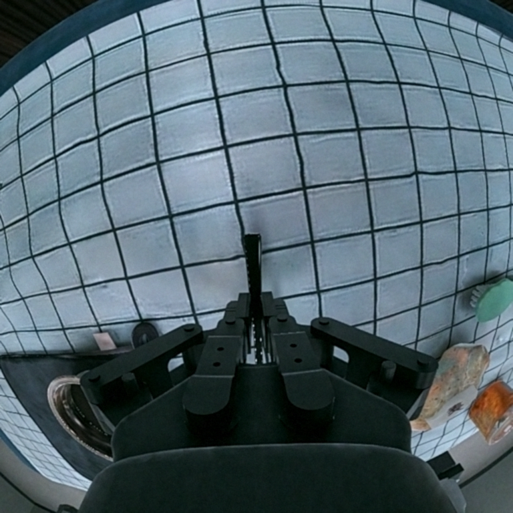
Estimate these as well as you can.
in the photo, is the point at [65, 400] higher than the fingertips No.
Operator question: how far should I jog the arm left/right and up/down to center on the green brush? Right by 24.7 cm, down by 1.2 cm.
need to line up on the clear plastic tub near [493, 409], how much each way Right by 33.7 cm, down by 19.1 cm.
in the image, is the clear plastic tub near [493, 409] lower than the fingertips Yes.
